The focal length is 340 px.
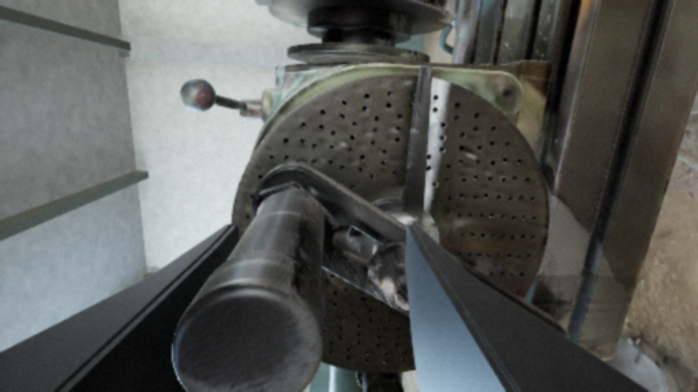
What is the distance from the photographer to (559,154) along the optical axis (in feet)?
0.712

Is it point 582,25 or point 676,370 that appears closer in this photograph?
point 582,25

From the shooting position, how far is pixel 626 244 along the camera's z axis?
0.759 ft

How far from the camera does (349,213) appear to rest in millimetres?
127

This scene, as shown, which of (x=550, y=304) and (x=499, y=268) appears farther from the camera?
(x=550, y=304)

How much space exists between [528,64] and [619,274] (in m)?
0.157

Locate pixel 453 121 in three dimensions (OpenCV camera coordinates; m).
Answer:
(0.045, -0.032, 0.148)

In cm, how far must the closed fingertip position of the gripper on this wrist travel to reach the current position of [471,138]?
9.3

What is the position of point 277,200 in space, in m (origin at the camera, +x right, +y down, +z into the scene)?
(-0.020, 0.001, 0.099)

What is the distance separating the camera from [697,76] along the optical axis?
0.204m

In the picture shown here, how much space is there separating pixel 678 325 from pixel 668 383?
0.648ft

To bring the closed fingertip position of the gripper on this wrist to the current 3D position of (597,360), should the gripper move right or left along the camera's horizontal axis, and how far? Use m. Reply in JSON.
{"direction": "right", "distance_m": 0.037}

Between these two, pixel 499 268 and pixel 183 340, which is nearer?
pixel 183 340

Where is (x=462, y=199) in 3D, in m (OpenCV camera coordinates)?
(0.052, 0.002, 0.158)

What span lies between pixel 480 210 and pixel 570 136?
0.322 feet

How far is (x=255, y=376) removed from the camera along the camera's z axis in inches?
2.14

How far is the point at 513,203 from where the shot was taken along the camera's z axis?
0.524 feet

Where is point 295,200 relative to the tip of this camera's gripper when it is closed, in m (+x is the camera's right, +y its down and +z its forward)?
(-0.008, -0.012, 0.007)

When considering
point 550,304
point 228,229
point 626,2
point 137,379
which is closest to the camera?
point 137,379

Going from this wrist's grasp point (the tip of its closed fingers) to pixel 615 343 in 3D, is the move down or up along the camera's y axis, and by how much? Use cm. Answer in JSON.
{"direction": "down", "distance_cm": 9.6}

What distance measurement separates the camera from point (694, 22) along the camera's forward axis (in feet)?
0.642

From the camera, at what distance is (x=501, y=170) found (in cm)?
15.5

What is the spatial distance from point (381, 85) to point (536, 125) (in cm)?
14.7

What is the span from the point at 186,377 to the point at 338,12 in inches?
10.32

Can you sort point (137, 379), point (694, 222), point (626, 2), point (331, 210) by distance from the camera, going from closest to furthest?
point (137, 379) < point (331, 210) < point (626, 2) < point (694, 222)

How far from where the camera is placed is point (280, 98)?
0.940ft

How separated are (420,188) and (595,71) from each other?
0.463 ft
